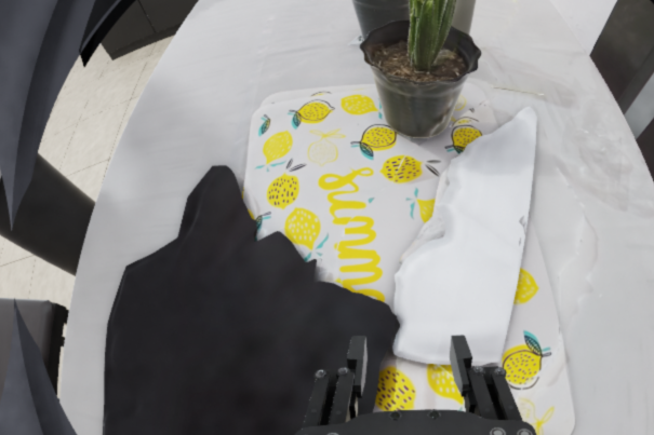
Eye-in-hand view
the lemon placemat at pixel x=333, y=89 separation from fingertips:
14.5 inches
left/right shift for the black pot at pixel x=423, y=34:
right by 0.8 inches
gripper lateral delta to pixel x=652, y=207:
right by 12.8 inches
the white shirt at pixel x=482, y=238 horizontal side vs hand:
right
